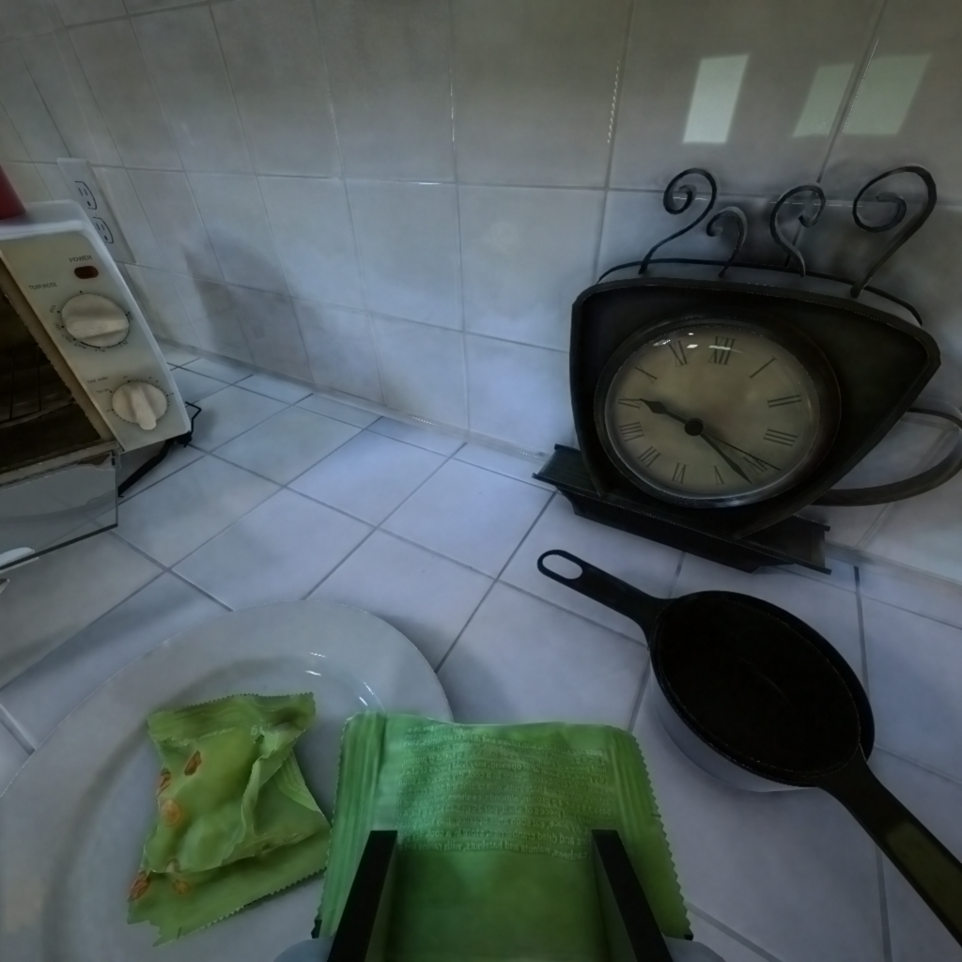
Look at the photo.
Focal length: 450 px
1. Is the black teapot clock at pixel (x=764, y=364) left or right of the gripper, and by how much? (in cm) Round it.
Right: 15 centimetres
2. Tell me the sideways distance I'd have to cover to line up with the black measuring cup at pixel (x=644, y=610). (in cm) Round it.
Right: 9 centimetres
3. If we only count the gripper's forward direction, how far is the black teapot clock at pixel (x=764, y=364) from the fingertips? (in cm) Round it.
12 centimetres
4. find the forward offset of the black measuring cup at pixel (x=644, y=610) from the fingertips along the approach axis
(in cm) Round it.
13 centimetres
5. Please report the up or down distance, in the wrist camera image, between the gripper's pointing line and the black teapot clock at pixel (x=764, y=364). (in cm) Round it.
Up: 17 centimetres
